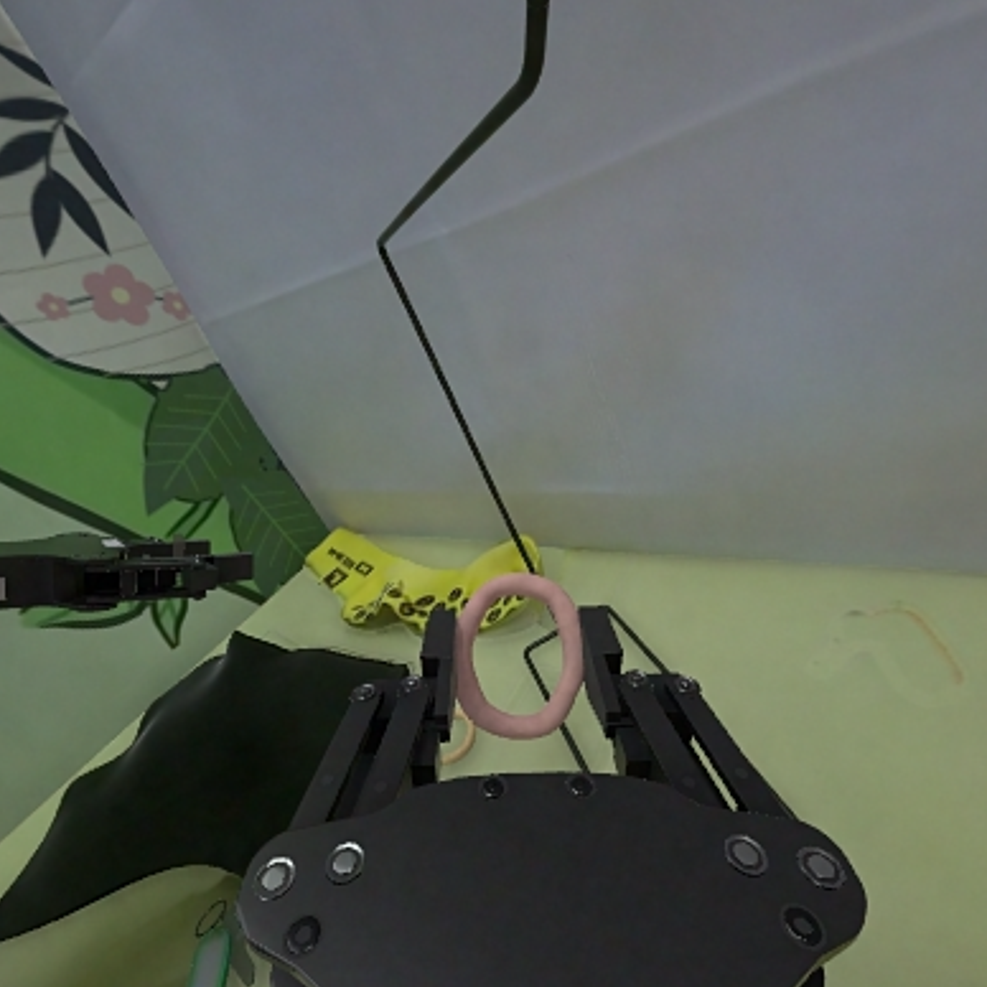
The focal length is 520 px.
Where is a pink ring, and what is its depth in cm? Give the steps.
Position in the image: (502, 586)
Opposite edges: (518, 572), (518, 740)
Apparent size = 740 - 572 = 168 px
Physical size: about 4.3 cm
Depth = focal length * physical size / apparent size = 520 * 4.3 / 168 = 13.3 cm
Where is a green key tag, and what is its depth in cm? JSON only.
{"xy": [214, 967], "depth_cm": 27.3}
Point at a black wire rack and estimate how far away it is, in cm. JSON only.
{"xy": [504, 105], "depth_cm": 12.0}
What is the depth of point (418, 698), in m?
0.113
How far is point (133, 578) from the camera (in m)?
0.249
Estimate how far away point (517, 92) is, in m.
0.114
